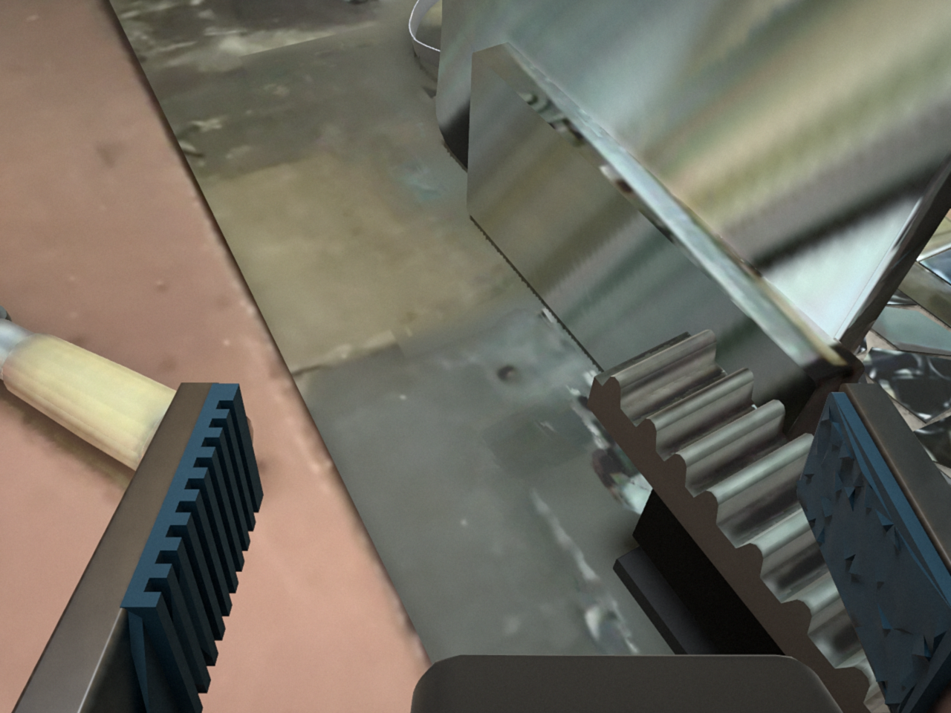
distance, fingertips to the spot at pixel (x=663, y=151) (metres) = 0.24
jaw tip to the spot at pixel (x=750, y=102) distance (metres) = 0.20
lateral correction for the spot at pixel (x=686, y=213) (metres; use signs: + is right) = 0.08
end effector approach distance the spot at pixel (x=686, y=213) (metres) = 0.20
